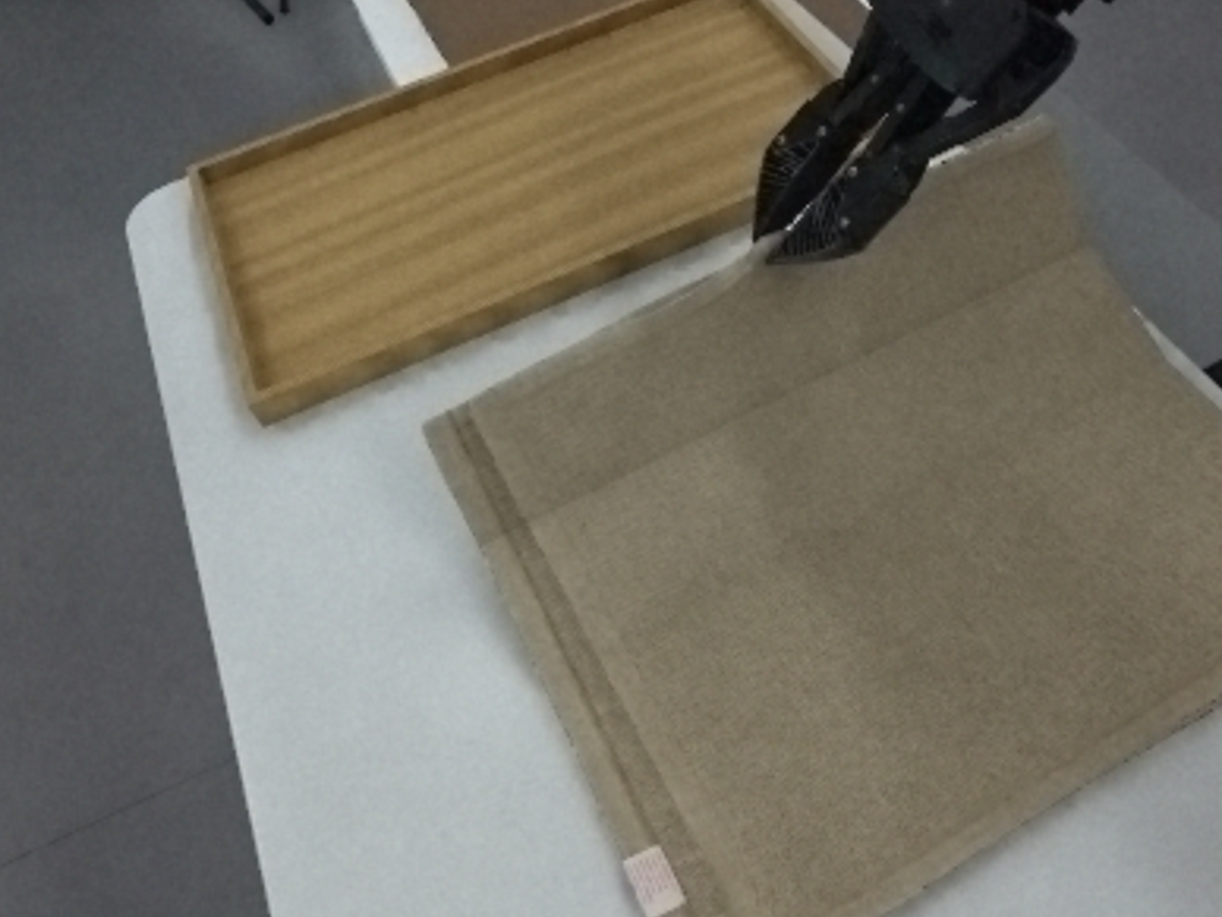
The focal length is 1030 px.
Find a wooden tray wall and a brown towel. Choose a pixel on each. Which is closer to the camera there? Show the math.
Wooden tray wall: pixel (253, 155), depth ≈ 81.6 cm
Brown towel: pixel (839, 691), depth ≈ 51.6 cm
Depths: 51.6 < 81.6
Closer: brown towel
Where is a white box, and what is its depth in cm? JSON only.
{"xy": [398, 45], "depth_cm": 209.8}
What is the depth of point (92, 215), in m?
2.06
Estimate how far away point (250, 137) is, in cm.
213.7
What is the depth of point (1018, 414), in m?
0.59
